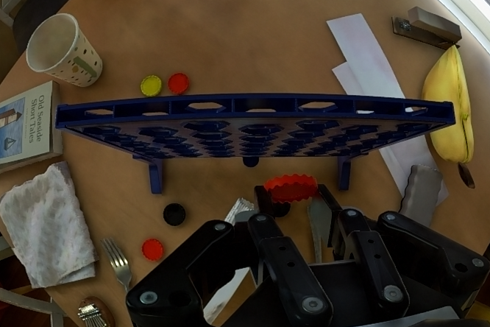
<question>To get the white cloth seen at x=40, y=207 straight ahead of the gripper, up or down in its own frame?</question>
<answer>down</answer>
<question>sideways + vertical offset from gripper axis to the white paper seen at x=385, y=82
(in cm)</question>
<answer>right 20.8; up 7.2</answer>
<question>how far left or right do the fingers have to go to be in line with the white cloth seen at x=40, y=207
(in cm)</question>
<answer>left 32.4</answer>
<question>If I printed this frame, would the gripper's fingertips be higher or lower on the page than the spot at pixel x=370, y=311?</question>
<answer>higher</answer>
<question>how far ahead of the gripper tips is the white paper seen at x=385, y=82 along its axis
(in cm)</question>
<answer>26.1</answer>
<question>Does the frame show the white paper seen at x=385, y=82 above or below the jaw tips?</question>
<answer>above</answer>
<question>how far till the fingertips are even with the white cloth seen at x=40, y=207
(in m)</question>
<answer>0.175</answer>
